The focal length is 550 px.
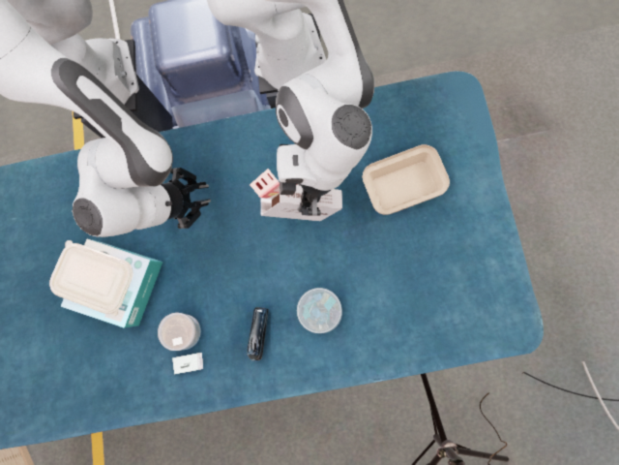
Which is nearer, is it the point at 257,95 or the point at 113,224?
the point at 113,224

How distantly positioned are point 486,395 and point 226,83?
1336 mm

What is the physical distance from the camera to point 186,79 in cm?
151.2

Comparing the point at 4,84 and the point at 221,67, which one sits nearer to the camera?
the point at 4,84

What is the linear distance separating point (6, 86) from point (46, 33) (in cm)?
33.9

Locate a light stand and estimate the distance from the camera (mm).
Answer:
[444, 449], 1452 mm

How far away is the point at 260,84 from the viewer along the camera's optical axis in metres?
1.42

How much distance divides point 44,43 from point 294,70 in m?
0.62

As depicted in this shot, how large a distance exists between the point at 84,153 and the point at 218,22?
0.64 m

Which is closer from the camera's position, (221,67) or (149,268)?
(149,268)

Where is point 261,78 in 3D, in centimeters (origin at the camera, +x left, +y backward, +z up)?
(12.4, -142.7, 39.6)

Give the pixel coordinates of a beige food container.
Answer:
(414, 178)

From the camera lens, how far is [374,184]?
1.35 m

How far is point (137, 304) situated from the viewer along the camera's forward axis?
129.3 cm

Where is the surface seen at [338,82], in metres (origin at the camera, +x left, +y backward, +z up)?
(-0.049, -0.909, 0.246)

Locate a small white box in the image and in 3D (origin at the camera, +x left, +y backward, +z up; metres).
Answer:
(196,363), at (0.263, -1.291, -0.306)

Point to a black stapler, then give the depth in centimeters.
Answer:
(257, 317), 127.0 centimeters

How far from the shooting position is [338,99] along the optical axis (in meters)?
0.91

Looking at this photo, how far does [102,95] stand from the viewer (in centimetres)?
89.1

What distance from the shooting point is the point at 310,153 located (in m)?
0.94

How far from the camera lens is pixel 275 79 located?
1.39 meters
